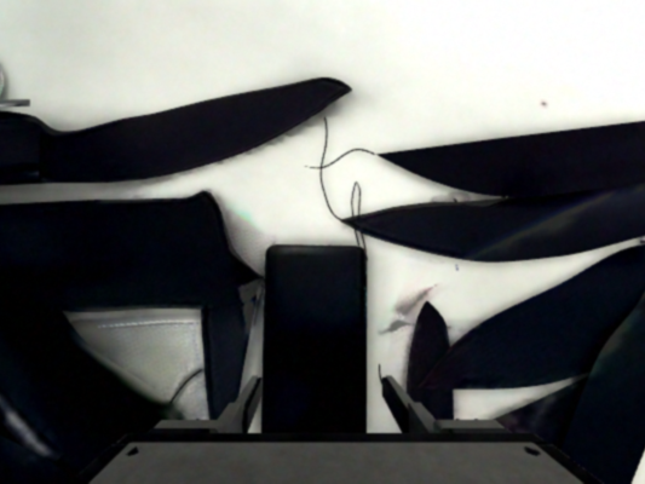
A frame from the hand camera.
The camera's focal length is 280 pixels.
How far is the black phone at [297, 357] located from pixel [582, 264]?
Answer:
roughly 0.260 m
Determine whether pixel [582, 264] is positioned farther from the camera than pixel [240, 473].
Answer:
yes
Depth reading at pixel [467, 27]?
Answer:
roughly 0.261 m
